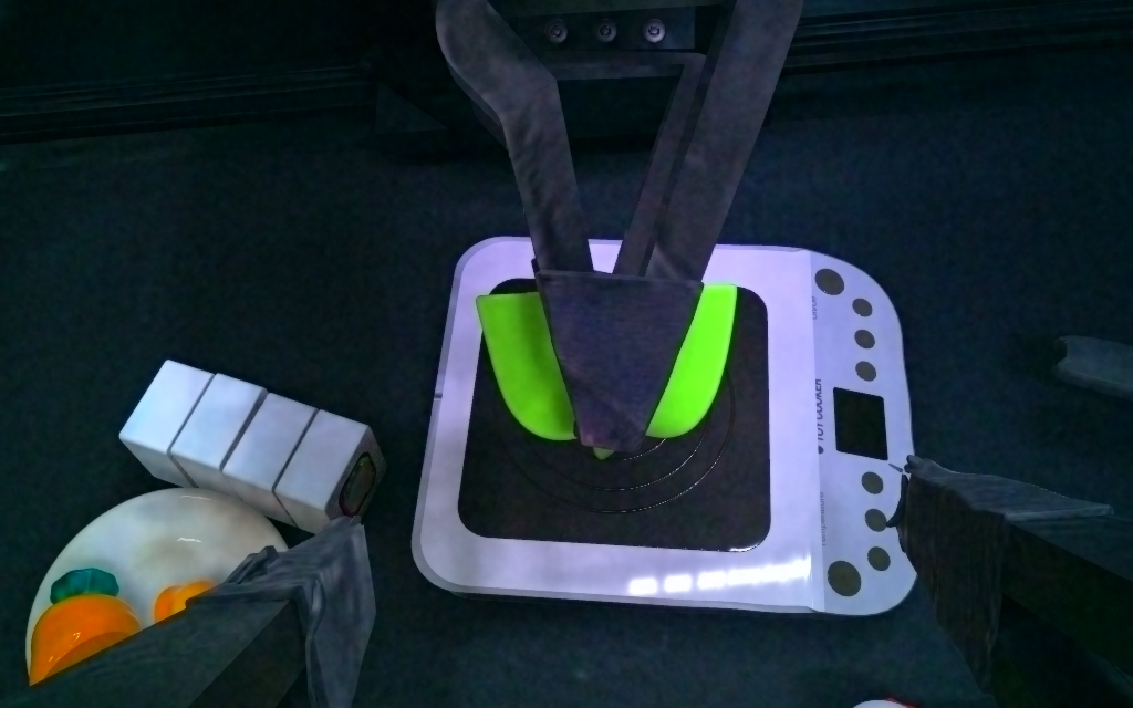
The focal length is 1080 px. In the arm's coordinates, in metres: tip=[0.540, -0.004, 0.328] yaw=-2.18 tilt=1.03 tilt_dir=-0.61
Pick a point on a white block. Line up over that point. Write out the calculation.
White block: pixel (267, 455)
Spot straight below the gripper: below the picture
Gap right in the picture: about -0.124 m
Gap up in the picture: about 0.125 m
Picture right, in the arm's axes = (cos(yaw), sin(yaw)) = (cos(-2.18), sin(-2.18)) = (-0.572, -0.820)
Picture up, in the arm's axes = (-sin(yaw), cos(yaw)) = (0.820, -0.572)
Move = gap right * picture right + gap up * picture up = -0.124 * (-0.572, -0.820) + 0.125 * (0.820, -0.572) = (0.173, 0.030) m
Goal = tip + move = (0.540, -0.004) + (0.173, 0.030) = (0.713, 0.026) m
Length of the move = sqrt(0.173^2 + 0.030^2) = 0.176 m
Lined up already (within 0.02 m)? 0.176 >= 0.02, so no
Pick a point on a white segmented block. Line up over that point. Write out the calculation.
White segmented block: pixel (339, 471)
Spot straight below the gripper: below the picture
Gap right in the picture: about -0.096 m
Gap up in the picture: about 0.116 m
Picture right, in the arm's axes = (cos(yaw), sin(yaw)) = (cos(-2.18), sin(-2.18)) = (-0.572, -0.820)
Picture up, in the arm's axes = (-sin(yaw), cos(yaw)) = (0.820, -0.572)
Move = gap right * picture right + gap up * picture up = -0.096 * (-0.572, -0.820) + 0.116 * (0.820, -0.572) = (0.150, 0.012) m
Goal = tip + move = (0.540, -0.004) + (0.150, 0.012) = (0.690, 0.008) m
Length of the move = sqrt(0.150^2 + 0.012^2) = 0.150 m
Lined up already (within 0.02 m)? 0.150 >= 0.02, so no
